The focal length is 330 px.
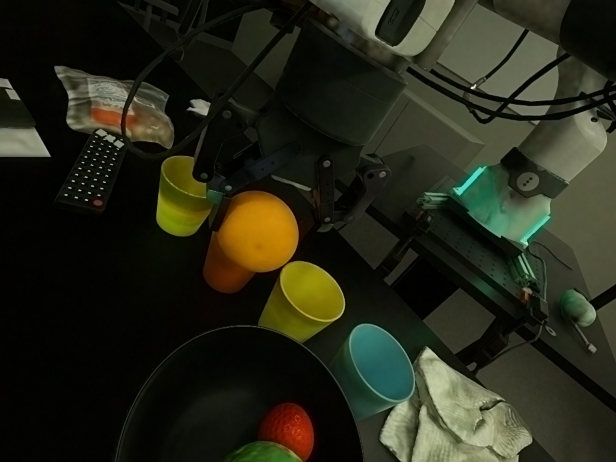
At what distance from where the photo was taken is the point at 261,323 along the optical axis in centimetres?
37.4

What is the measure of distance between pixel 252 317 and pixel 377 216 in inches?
12.47

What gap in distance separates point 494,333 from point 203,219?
0.492 meters

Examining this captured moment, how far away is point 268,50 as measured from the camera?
0.183m

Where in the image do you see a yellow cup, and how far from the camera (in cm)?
(307, 300), 40.0 cm

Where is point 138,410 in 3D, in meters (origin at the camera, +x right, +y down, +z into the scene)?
(-0.110, 0.116, 0.216)

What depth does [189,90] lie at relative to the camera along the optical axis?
2.604 feet

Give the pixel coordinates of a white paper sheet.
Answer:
(27, 137)

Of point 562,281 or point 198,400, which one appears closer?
point 198,400

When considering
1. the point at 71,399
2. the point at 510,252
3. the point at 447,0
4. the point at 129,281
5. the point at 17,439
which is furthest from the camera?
the point at 510,252

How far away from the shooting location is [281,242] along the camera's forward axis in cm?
27.5

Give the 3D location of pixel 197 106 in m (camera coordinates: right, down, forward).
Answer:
(-0.241, -0.272, 0.729)

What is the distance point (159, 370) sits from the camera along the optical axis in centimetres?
22.2

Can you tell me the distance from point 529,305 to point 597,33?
49.1cm

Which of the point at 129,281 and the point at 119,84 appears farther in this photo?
the point at 119,84

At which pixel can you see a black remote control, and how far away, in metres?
[76,194], 0.381 metres

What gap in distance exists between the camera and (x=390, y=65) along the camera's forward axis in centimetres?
18.7

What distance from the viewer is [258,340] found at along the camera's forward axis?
287 millimetres

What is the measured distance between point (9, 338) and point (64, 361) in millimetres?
45

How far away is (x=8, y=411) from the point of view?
234 millimetres
